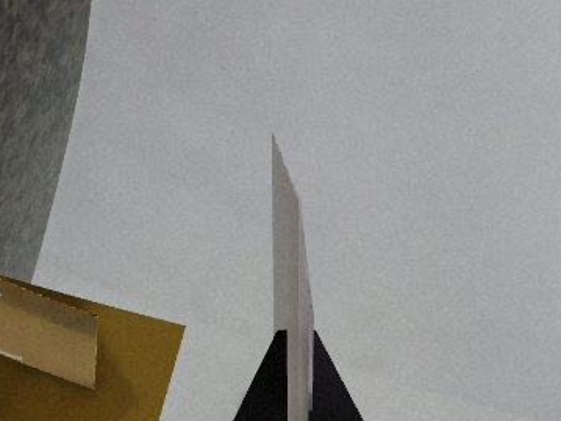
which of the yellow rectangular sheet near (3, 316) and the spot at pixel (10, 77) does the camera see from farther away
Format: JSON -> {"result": "spot at pixel (10, 77)"}
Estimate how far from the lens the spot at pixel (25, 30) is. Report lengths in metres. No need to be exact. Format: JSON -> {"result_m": 0.38}
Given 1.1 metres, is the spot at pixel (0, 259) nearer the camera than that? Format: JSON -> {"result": true}
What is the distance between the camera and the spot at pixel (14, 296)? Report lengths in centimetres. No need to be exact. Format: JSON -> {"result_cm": 25}
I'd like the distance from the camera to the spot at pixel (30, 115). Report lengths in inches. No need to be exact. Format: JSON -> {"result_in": 19}
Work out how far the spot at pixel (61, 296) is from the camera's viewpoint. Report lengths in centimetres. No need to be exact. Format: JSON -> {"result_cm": 44}
